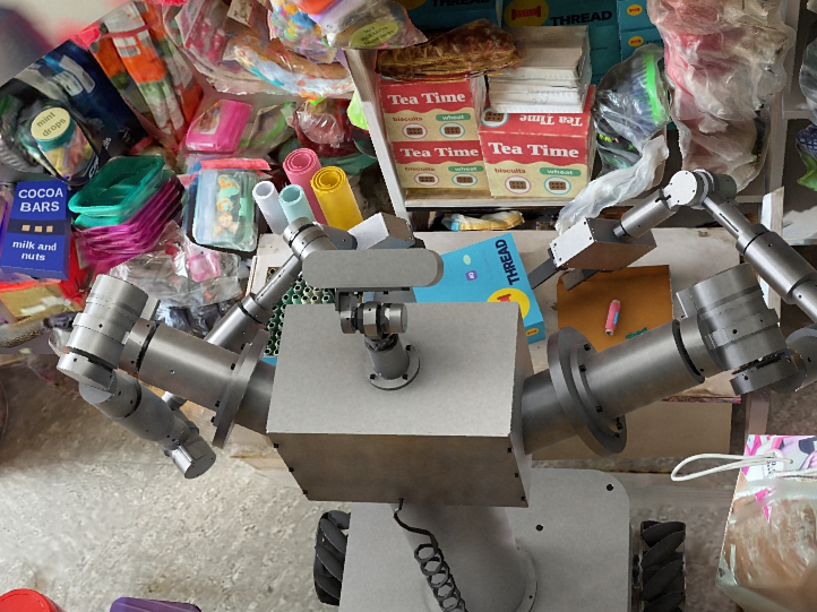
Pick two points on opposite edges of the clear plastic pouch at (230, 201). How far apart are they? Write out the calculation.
Real size ≈ 17.1 cm
Endpoints: (224, 247), (236, 158)
Size in the image = √((236 - 224)² + (247 - 158)²) = 90 px
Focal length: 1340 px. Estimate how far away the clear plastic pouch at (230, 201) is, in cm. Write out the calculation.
Distance from the camera = focal length · real size / size in the image = 1340 · 17.1 / 90 = 254.6 cm
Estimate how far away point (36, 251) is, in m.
2.644
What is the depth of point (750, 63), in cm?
191.0
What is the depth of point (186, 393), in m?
1.735
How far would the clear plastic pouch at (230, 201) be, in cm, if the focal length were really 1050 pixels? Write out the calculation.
Distance from the camera = focal length · real size / size in the image = 1050 · 17.1 / 90 = 199.5 cm
